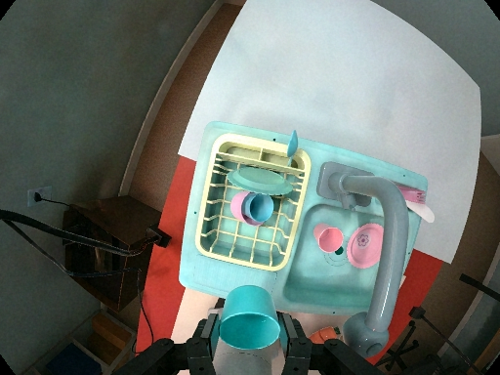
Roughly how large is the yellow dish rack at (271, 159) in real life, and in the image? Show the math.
Actual size ≈ 18.2 cm
Edges: (239, 264), (265, 139)
Size in pixels = √((265 - 239)² + (264 - 139)²) = 128 px
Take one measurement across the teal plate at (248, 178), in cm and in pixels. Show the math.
Actual size ≈ 8.9 cm
Edges: (227, 174), (292, 187)
Size in pixels = √((292 - 227)² + (187 - 174)²) = 66 px
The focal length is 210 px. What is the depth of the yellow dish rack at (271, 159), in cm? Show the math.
Depth = focal length × actual size / size in pixels = 210 × 18.2 / 128 = 29.9 cm
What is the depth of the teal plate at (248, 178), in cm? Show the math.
Depth = focal length × actual size / size in pixels = 210 × 8.9 / 66 = 28.3 cm
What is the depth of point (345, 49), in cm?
36.4
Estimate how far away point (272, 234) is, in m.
0.328
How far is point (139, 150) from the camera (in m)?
1.136
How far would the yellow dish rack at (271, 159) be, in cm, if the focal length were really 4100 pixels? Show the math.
Depth = focal length × actual size / size in pixels = 4100 × 18.2 / 128 = 583.0 cm
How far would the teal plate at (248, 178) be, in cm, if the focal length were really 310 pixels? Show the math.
Depth = focal length × actual size / size in pixels = 310 × 8.9 / 66 = 41.8 cm
